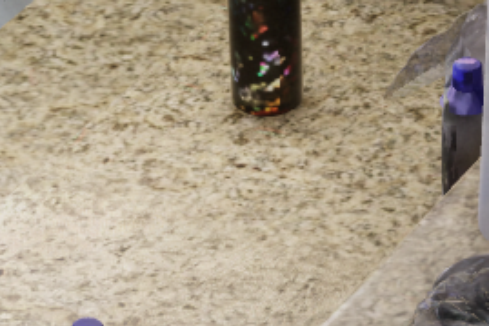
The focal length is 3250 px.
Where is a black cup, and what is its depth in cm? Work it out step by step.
Position in the image: (264, 90)
Opposite edges: (229, 59), (301, 56)
Size in the image = sqrt((301 - 229)^2 + (59 - 56)^2) = 72 px
True size ≈ 7.5 cm
Distance = focal length * true size / size in the image = 3250 * 7.5 / 72 = 338.5 cm
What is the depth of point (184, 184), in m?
3.309
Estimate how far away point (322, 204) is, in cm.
325.9
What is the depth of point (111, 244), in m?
3.232
